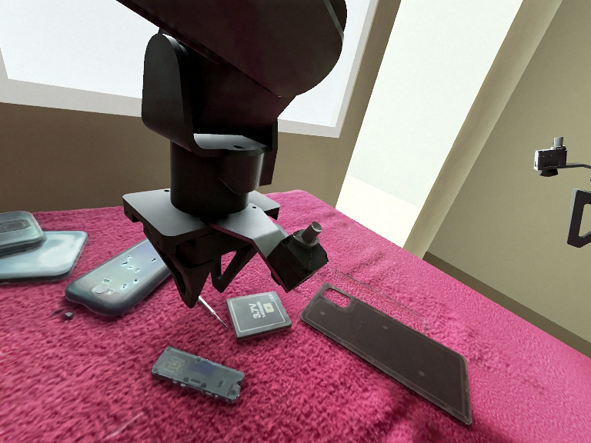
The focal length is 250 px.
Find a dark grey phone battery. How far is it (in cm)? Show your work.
Location: (270, 314)
Edge pixels: (230, 320), (283, 307)
Apparent span = √((283 - 230)² + (320 - 307)²) = 55 px
Actual span ≈ 5.4 cm
Distance = focal length · actual span / apparent span = 250 · 5.4 / 55 = 24.5 cm
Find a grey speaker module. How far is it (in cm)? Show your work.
Location: (205, 378)
Edge pixels: (157, 360), (240, 389)
Apparent span = √((240 - 157)² + (389 - 360)²) = 88 px
Actual span ≈ 6.5 cm
Distance = focal length · actual span / apparent span = 250 · 6.5 / 88 = 18.5 cm
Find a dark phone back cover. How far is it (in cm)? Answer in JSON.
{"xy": [366, 323], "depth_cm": 26.7}
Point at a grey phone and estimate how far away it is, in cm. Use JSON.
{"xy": [152, 272], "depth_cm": 25.4}
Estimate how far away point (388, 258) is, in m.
0.407
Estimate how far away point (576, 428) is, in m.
0.216
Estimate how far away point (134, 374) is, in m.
0.179
